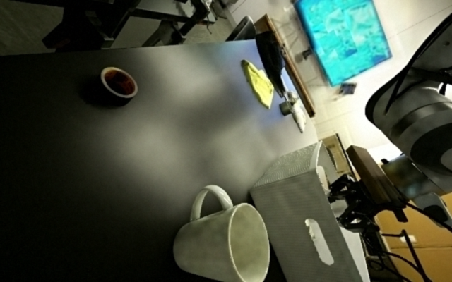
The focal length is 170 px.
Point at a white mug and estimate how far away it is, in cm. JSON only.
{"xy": [235, 241], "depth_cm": 24.3}
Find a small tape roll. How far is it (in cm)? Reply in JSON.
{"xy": [131, 88], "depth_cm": 25.3}
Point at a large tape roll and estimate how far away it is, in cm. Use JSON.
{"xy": [286, 108], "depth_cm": 101.9}
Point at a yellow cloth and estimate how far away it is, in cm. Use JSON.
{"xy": [255, 81], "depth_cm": 76.5}
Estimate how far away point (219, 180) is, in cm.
36.1
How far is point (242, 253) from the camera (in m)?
0.229
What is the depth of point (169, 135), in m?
0.299
